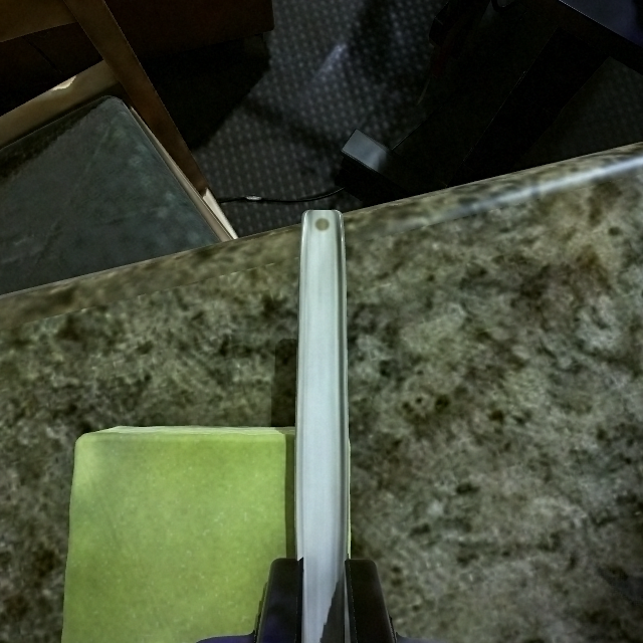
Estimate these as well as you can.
Distance from camera to the white utensil @ (319, 403): does it exceed 6cm? True or false?
true
Range to pixel (333, 14)?
121.9cm
Tell me how far into the scene pixel (45, 382) sits, measured from the camera.
13.4cm
